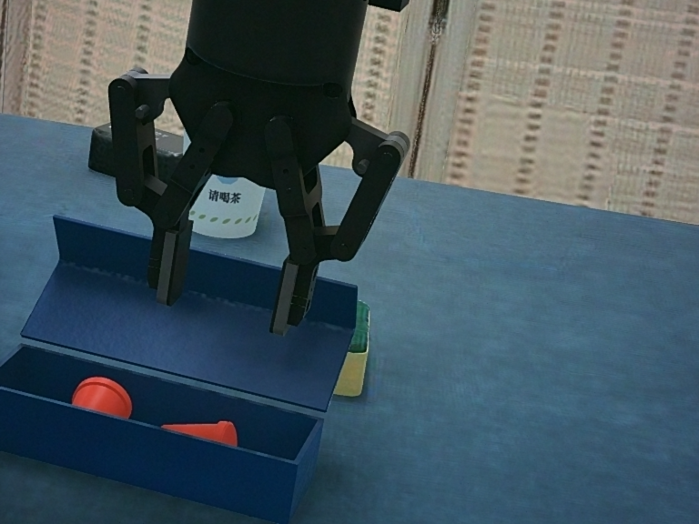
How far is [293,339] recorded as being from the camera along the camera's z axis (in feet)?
2.565

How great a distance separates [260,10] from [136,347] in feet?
0.686

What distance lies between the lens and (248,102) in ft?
2.250

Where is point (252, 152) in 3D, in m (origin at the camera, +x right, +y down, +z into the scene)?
(-0.043, -0.049, 0.693)

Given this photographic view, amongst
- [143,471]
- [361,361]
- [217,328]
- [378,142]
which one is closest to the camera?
[378,142]

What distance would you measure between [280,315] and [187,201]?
67 millimetres

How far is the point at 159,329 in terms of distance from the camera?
78.4 cm

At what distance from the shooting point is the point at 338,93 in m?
0.678

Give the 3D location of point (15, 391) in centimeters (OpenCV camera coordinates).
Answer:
(-15.6, 6.1, 73.4)

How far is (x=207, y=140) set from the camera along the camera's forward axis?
2.260 feet

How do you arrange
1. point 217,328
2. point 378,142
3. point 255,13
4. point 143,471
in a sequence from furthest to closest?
1. point 217,328
2. point 143,471
3. point 378,142
4. point 255,13

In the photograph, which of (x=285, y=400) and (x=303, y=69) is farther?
(x=285, y=400)

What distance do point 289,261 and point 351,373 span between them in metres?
0.162

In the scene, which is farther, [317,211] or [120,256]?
[120,256]

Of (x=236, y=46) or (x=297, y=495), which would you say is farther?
(x=297, y=495)

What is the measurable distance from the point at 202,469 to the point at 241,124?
16.2cm

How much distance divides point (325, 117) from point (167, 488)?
19.1cm

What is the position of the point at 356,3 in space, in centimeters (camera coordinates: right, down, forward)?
(0.3, -10.9, 65.9)

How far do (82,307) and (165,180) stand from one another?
0.334m

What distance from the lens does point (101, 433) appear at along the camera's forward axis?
72.9 cm

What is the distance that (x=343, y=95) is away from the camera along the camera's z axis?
679 mm

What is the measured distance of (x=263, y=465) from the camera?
715 millimetres

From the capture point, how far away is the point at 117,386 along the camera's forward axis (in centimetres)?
76.0
